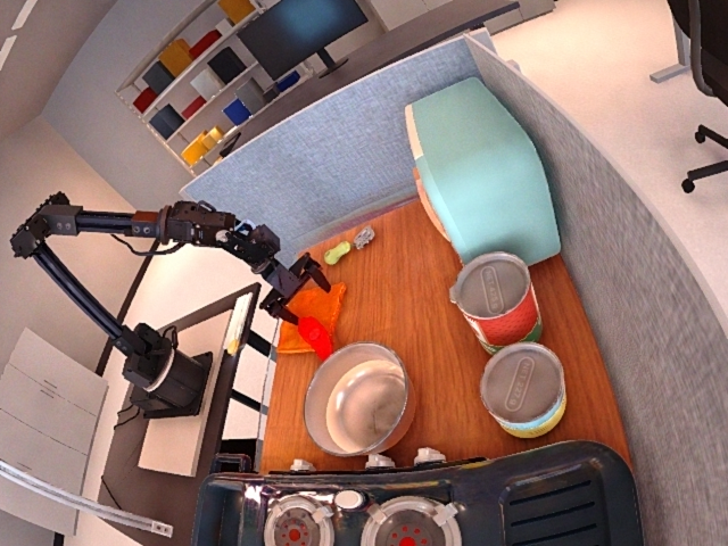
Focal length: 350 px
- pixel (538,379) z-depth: 0.230 m
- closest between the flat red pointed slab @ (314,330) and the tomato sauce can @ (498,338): the tomato sauce can
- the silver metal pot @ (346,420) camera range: 0.357 m
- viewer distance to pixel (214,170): 0.636 m
